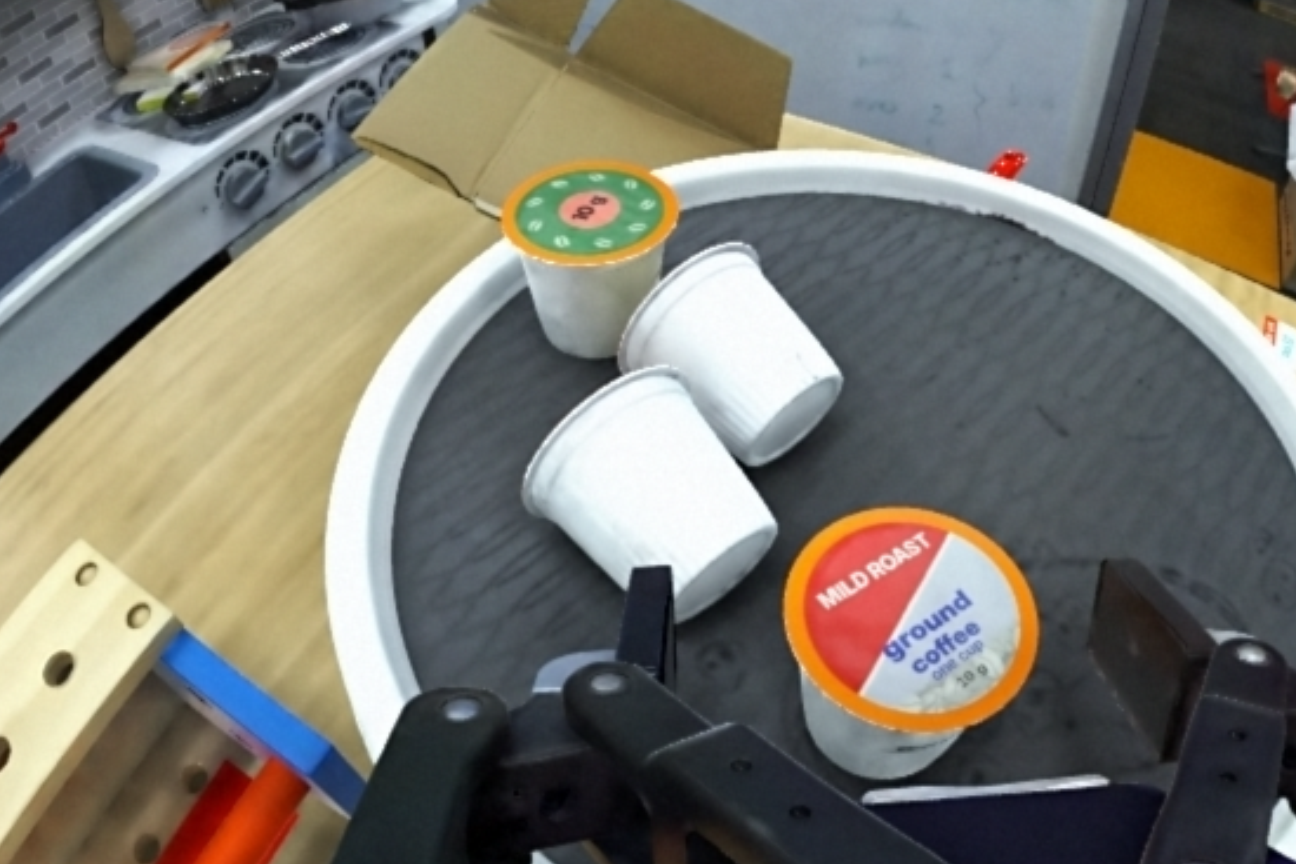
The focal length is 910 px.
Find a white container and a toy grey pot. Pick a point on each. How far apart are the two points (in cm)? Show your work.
White container: at (880, 603), depth: about 17.2 cm
Toy grey pot: at (319, 3), depth: about 73.8 cm
Difference across the image: about 68.8 cm
Depth difference = 73.8 - 17.2 = 56.6 cm
Straight-line distance = sqrt(difference across the image^2 + depth difference^2) = sqrt(68.8^2 + 56.6^2) = 89.1 cm
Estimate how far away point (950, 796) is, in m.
0.097
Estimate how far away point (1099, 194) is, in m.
1.118
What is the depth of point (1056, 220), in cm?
31.1
